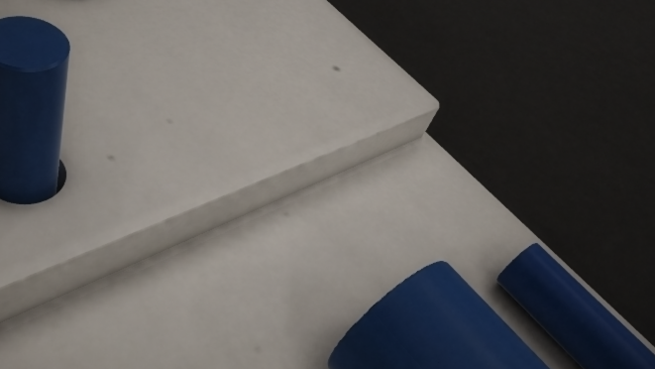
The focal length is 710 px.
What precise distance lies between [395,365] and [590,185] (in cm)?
13.9

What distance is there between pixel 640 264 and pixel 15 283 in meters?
0.181

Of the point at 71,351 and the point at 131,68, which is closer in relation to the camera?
the point at 71,351

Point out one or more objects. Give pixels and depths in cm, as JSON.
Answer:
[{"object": "blue peg", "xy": [27, 73], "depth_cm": 11.9}, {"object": "thin blue rod", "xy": [559, 307], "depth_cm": 17.7}]

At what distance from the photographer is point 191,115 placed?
17.6 centimetres

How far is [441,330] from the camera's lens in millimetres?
133

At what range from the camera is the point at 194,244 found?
0.548 ft

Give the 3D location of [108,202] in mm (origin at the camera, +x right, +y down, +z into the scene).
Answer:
(-47, 4, 150)

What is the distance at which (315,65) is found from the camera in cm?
20.6

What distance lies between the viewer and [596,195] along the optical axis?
243mm

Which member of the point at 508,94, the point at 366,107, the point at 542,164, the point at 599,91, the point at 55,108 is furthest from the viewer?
the point at 599,91

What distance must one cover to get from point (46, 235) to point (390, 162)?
0.104 meters

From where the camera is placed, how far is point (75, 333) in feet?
0.468

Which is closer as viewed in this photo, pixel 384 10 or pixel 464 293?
pixel 464 293

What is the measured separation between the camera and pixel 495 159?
0.239 m

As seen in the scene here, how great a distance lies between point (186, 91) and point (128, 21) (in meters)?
0.031

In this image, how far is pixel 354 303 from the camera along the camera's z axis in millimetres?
171

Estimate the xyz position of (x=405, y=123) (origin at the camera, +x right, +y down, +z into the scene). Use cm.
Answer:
(2.2, -1.7, 20.4)
